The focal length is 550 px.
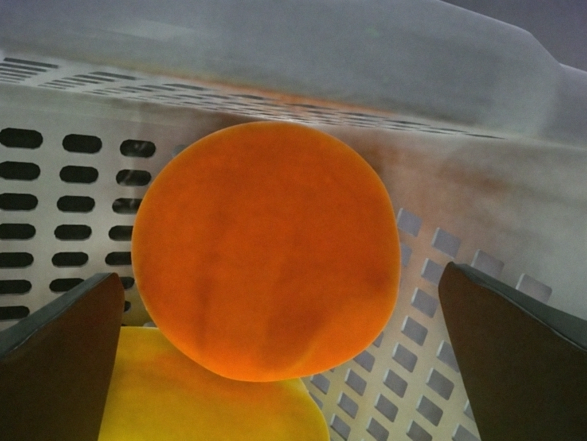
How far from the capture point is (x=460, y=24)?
0.244 ft

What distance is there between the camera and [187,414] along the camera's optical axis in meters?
0.151

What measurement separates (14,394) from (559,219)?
12.5cm

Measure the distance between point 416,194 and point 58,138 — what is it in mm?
105

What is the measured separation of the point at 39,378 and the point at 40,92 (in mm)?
79

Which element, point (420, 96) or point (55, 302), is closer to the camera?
point (420, 96)

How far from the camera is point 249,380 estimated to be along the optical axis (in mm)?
151

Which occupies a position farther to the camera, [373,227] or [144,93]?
[373,227]

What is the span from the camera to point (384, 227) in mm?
144

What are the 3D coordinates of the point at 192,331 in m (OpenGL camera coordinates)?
(-0.025, -0.027, -0.135)

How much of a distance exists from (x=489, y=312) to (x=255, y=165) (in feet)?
0.206

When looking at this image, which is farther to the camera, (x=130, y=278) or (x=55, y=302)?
(x=130, y=278)

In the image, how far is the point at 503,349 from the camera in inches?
4.53

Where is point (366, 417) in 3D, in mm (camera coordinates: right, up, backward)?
(26, -69, -193)

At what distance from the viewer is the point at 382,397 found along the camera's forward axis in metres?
0.237

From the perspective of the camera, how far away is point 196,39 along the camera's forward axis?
5.8cm

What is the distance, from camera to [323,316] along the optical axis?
140 millimetres
